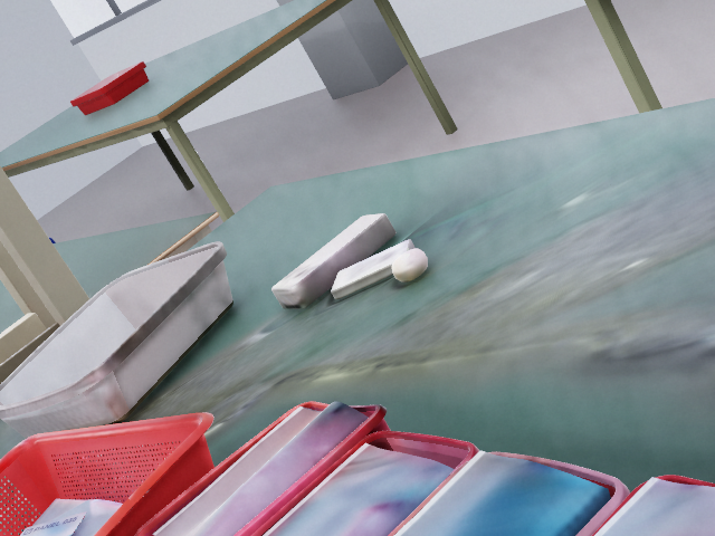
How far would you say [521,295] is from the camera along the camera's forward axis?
125.8 cm

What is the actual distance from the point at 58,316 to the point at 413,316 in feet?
2.875

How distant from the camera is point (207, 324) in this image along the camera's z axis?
1.692 meters

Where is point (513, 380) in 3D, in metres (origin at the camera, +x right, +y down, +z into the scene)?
(0.139, 0.100, 1.101)

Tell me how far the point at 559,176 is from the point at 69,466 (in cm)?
67.3

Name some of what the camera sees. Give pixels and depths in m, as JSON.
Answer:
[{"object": "white plastic container", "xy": [136, 310], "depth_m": 1.868}, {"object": "small white block", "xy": [359, 277], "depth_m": 1.530}, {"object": "long white block", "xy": [360, 240], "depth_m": 1.619}, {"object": "red basket", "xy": [375, 410], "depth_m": 1.017}]

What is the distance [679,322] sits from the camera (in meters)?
1.036

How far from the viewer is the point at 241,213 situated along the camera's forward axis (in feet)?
7.353

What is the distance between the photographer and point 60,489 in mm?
1351

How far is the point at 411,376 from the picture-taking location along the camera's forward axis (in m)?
1.221

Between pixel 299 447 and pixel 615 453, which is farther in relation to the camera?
pixel 299 447

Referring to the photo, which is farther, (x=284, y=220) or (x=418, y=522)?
(x=284, y=220)

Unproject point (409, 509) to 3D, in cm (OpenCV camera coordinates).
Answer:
(3.7, 17.0, 87.0)

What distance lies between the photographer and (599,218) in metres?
1.332

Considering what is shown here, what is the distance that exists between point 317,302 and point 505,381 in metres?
0.507

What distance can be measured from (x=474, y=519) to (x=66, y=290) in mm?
1377

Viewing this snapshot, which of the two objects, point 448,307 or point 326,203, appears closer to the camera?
point 448,307

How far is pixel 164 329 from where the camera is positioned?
5.267ft
